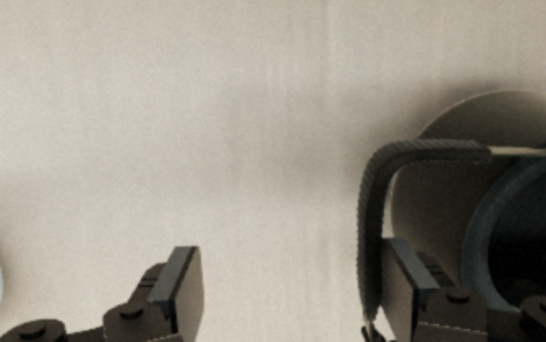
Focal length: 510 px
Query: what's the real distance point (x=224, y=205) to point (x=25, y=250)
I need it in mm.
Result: 85
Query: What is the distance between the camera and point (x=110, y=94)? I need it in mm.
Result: 203
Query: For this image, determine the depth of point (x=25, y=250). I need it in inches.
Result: 8.5
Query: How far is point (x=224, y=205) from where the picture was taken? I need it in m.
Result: 0.216
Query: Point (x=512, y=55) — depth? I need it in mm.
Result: 208
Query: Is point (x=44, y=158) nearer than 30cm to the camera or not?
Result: yes
